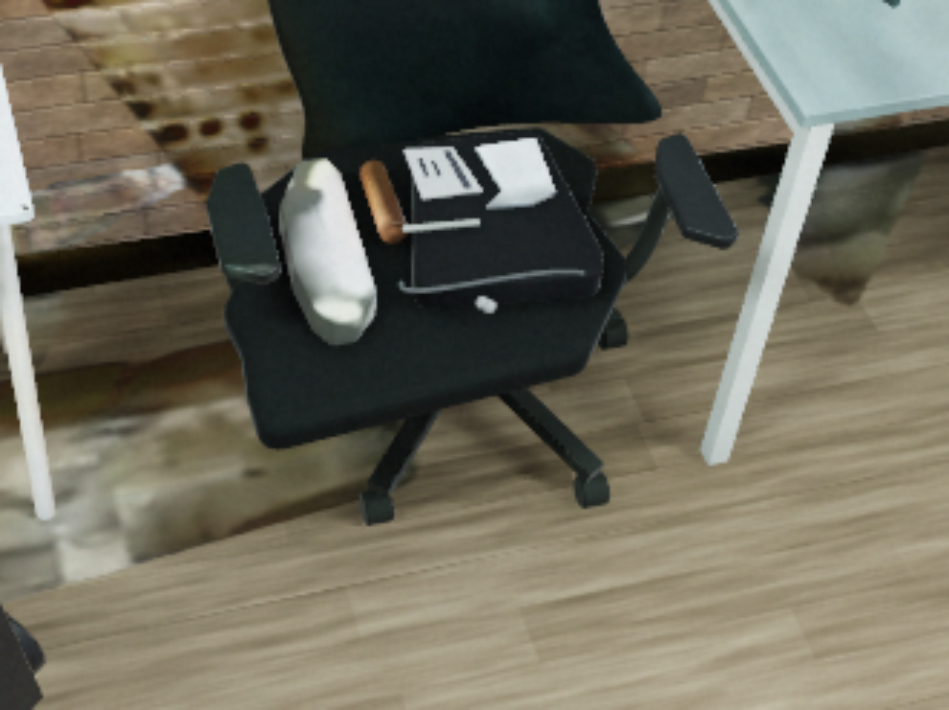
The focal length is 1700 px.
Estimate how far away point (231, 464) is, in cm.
270.7
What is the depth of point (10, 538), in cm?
258.8
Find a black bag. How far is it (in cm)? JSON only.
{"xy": [481, 263], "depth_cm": 232.4}
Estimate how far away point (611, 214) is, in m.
3.153
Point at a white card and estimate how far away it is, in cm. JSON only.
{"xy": [427, 165], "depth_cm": 244.9}
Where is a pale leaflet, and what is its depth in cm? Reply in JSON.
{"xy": [524, 188], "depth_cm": 242.1}
